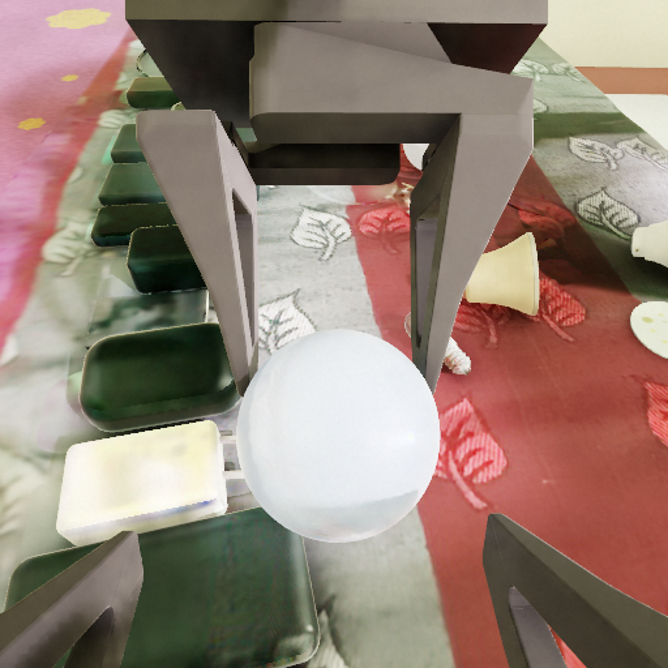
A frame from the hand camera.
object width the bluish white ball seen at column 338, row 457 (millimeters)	55
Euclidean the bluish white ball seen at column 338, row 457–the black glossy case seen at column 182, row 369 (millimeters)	172
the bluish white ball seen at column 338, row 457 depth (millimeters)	112
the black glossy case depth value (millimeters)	262
